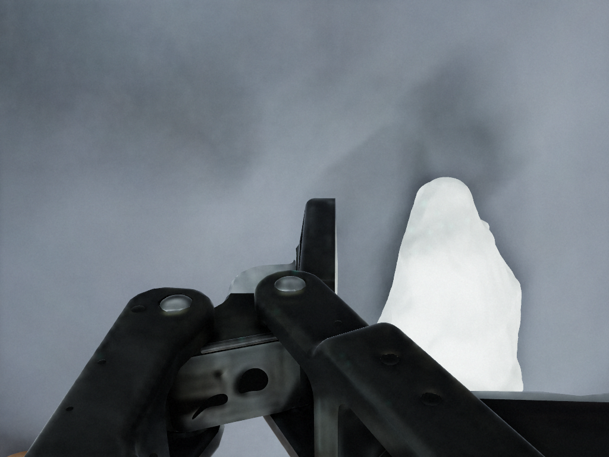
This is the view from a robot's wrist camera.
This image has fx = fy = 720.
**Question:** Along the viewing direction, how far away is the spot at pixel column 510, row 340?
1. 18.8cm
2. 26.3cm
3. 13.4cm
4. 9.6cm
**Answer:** 1

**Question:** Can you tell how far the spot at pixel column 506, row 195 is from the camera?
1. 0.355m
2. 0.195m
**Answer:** 2

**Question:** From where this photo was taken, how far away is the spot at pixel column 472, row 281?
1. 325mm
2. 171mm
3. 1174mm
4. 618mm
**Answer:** 2

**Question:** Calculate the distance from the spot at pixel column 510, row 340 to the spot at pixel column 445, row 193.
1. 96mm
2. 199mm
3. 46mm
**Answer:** 3

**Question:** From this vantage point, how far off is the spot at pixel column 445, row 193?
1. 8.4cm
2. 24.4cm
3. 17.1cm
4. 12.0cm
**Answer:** 3

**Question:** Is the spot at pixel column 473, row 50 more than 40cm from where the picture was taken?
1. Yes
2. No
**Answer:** 2

